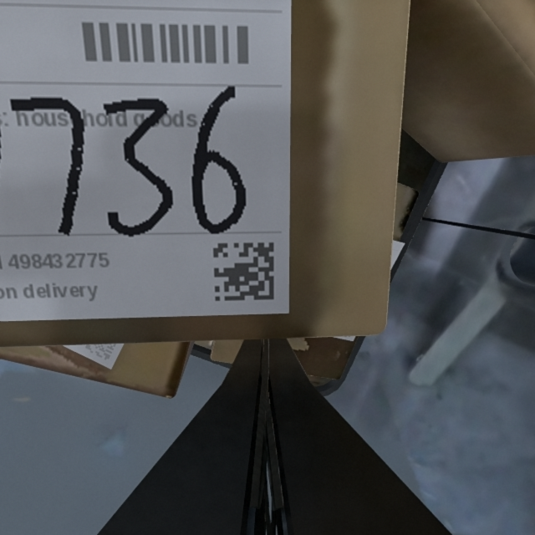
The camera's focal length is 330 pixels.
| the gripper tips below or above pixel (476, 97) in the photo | below |
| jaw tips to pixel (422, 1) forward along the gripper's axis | 3in |
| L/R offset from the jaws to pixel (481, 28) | right 3in |
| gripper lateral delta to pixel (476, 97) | right 4in |
